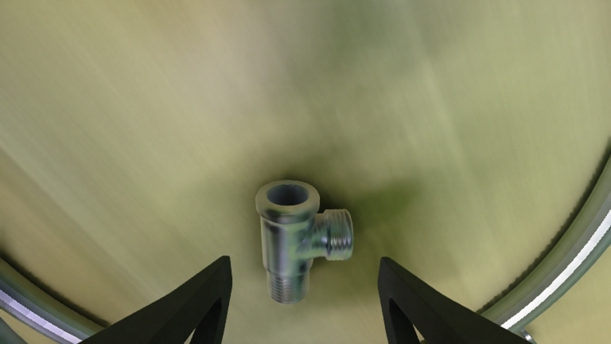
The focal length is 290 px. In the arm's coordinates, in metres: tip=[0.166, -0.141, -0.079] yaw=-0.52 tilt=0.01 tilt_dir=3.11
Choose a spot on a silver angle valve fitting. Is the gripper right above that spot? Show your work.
Silver angle valve fitting: at (297, 223)
Spot straight below the gripper: (305, 254)
Offset right in the image ≈ -0.003 m
Offset up in the image ≈ 0.017 m
Image right, in the arm's axes = (cos(yaw), sin(yaw)) = (cos(-0.52), sin(-0.52)) = (0.868, -0.497)
Image up, in the arm's axes = (-sin(yaw), cos(yaw)) = (0.497, 0.868)
Move = offset right × image right + offset up × image up = -0.003 × (0.868, -0.497) + 0.017 × (0.497, 0.868) = (0.006, 0.016) m
Target = tip + move = (0.166, -0.141) + (0.006, 0.016) = (0.172, -0.125) m
Distance to move = √(0.006² + 0.016²) = 0.017 m
Lined up (within 0.02 m)? 0.017 < 0.02, so yes
